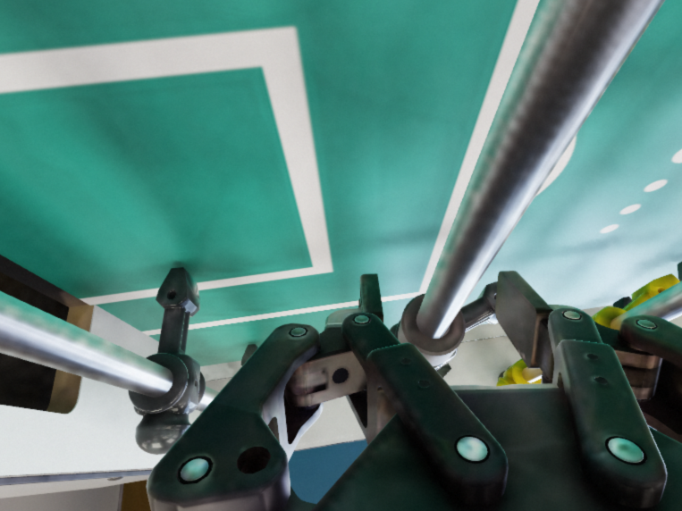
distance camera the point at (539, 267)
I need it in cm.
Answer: 37.0 cm
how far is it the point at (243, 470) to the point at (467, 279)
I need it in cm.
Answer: 8.6 cm
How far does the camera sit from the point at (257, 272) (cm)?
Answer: 30.3 cm
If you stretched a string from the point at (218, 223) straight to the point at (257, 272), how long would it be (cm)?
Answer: 7.3 cm
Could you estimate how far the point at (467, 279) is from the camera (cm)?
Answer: 13.3 cm
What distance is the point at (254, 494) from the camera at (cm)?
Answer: 7.2 cm
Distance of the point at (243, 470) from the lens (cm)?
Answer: 7.9 cm
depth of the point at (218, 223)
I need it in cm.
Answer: 23.7 cm
